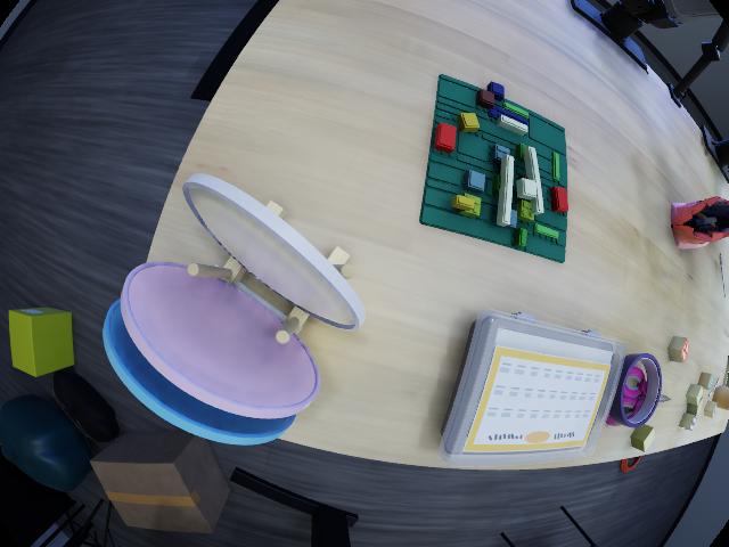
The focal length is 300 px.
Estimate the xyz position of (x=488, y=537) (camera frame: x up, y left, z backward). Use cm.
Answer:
(-152.9, -71.7, -118.1)

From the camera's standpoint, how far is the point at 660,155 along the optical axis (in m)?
0.30

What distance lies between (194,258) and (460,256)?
0.713ft

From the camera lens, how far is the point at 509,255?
25.0cm

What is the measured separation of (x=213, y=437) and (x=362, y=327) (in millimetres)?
147

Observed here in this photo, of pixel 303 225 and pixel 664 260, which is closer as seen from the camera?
pixel 303 225

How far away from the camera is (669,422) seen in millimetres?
295

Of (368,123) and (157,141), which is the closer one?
(368,123)

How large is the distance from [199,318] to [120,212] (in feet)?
4.42

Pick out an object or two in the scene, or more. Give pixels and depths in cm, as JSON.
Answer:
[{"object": "tape roll", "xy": [622, 419], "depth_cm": 23.3}, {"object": "closed carton", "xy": [174, 489], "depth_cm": 72.2}, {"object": "pink plate", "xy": [234, 345], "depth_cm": 14.2}, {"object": "wooden plate rack", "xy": [284, 335], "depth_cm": 14.5}, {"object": "clear plastic box", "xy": [535, 416], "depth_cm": 20.7}, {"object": "white plate", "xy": [230, 220], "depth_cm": 11.5}]

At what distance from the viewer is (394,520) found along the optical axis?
1.12 metres

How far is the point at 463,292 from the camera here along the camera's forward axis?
0.796 ft

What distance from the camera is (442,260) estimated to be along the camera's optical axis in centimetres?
24.1

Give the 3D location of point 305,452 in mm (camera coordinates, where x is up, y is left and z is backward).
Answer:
(-739, 242, -1083)

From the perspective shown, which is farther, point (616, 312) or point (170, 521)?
point (170, 521)

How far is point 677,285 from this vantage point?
0.30m

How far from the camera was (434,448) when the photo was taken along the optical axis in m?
0.23

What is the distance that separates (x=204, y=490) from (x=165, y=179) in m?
1.26
